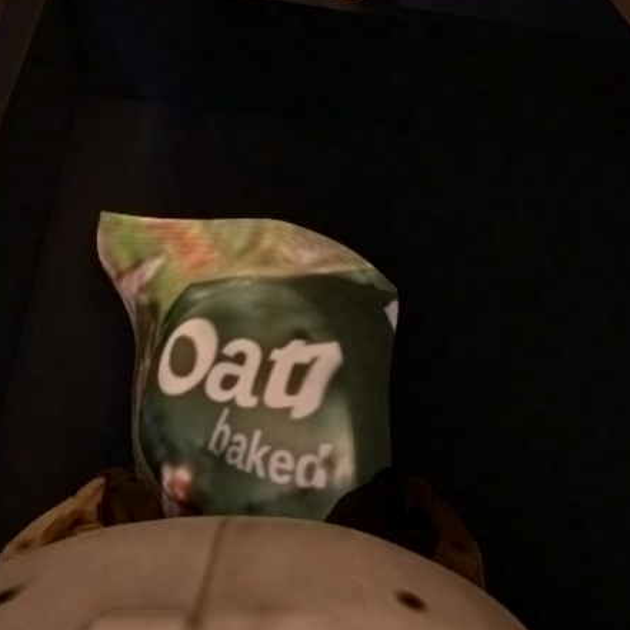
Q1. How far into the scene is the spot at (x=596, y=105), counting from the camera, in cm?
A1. about 39.2 cm

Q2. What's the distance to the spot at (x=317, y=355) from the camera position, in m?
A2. about 0.159 m

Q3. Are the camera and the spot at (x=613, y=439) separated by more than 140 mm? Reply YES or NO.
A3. YES

